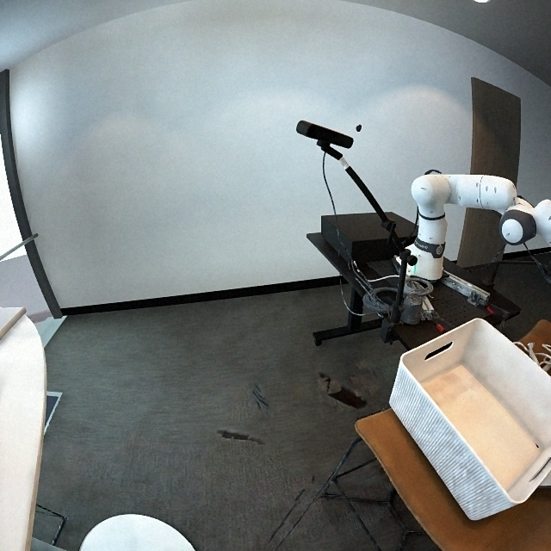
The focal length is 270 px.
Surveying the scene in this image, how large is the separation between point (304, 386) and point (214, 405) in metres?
0.52

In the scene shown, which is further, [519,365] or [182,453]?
[182,453]

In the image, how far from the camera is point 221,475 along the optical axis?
3.285 feet

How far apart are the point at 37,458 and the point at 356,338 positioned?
1.87 metres

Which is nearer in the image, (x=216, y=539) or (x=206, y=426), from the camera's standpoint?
(x=216, y=539)

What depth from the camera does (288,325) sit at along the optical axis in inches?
79.25

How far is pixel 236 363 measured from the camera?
5.510 feet

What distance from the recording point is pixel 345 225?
1322 mm

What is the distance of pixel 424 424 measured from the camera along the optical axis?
0.41m

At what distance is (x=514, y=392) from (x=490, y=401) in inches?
2.74

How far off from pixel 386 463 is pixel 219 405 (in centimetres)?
116.2

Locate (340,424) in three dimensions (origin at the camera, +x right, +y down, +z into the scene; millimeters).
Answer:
(335, 765, 1230)

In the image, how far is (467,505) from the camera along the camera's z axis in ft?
0.89

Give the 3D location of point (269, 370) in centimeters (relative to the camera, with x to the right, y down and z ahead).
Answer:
(-4.0, 58.9, 161.4)

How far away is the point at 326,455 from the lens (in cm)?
107.9

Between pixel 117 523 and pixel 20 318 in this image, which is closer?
pixel 20 318

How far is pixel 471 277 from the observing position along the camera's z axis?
3.309ft
